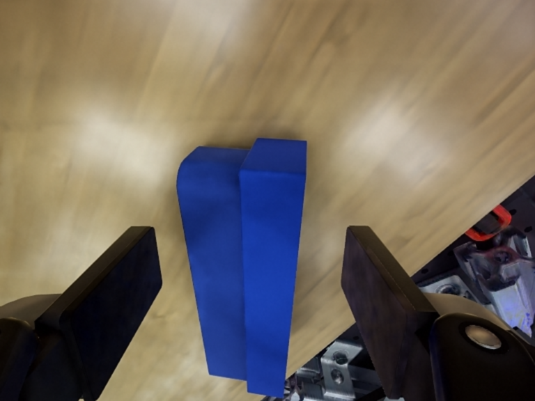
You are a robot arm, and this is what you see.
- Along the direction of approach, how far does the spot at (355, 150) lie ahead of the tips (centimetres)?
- 2.9 centimetres.
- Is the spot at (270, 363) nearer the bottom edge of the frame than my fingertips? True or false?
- True.
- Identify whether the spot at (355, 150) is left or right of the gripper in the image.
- Right.
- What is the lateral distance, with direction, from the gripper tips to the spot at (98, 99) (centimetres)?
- 5.5 centimetres left.
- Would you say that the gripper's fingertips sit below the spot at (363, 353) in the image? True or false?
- False.
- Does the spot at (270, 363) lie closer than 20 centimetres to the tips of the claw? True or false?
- True.
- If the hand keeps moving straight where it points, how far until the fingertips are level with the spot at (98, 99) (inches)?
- 0.9 inches.
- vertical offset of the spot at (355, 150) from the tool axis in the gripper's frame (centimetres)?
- 2.8 centimetres up.
